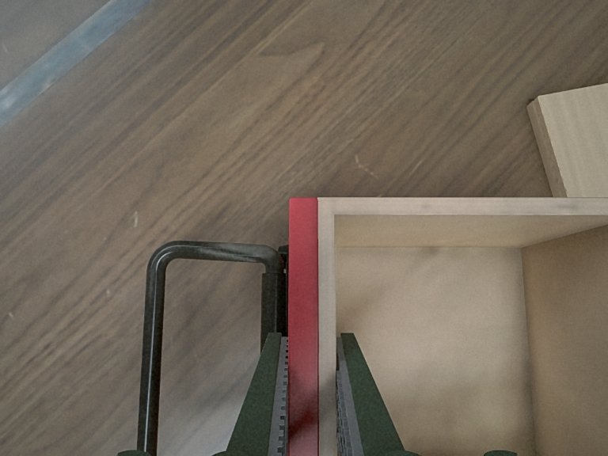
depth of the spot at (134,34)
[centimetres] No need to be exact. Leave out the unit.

28

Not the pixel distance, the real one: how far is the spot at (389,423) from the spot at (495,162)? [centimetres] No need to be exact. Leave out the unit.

21

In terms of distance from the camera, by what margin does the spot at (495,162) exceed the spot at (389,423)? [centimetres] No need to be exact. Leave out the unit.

16

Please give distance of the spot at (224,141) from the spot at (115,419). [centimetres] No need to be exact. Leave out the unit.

16

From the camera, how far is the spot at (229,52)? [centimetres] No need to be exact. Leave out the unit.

28

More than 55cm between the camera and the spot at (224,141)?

no

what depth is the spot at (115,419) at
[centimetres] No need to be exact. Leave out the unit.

25

